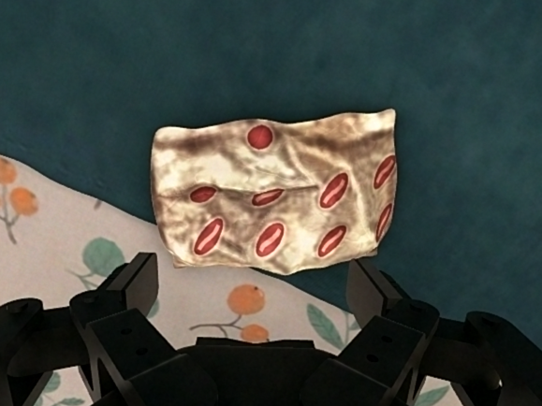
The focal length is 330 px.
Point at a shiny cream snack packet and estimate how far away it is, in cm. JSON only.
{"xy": [307, 221], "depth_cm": 19.9}
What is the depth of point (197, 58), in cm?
20.1
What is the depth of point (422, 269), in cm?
24.1
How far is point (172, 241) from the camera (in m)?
0.208
